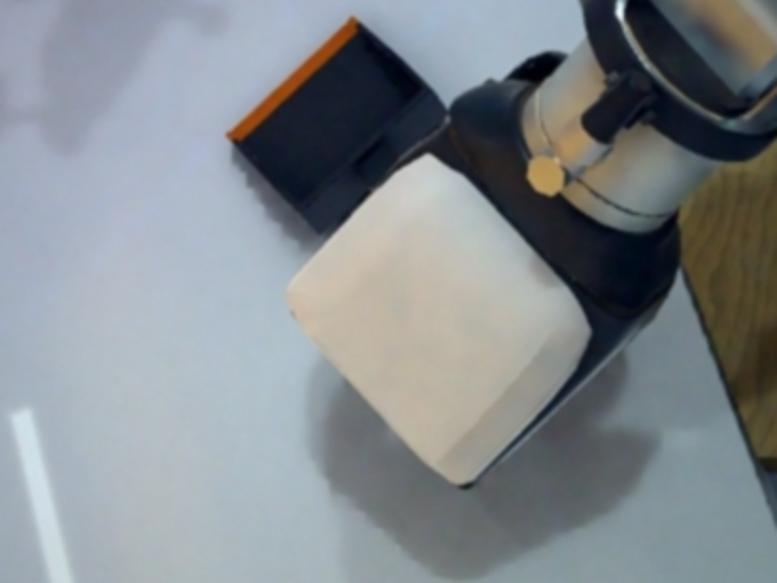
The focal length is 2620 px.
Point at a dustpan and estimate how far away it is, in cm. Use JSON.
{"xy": [371, 88], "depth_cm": 91.5}
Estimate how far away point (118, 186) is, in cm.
94.4
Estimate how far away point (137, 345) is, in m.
0.918
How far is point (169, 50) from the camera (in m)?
0.958
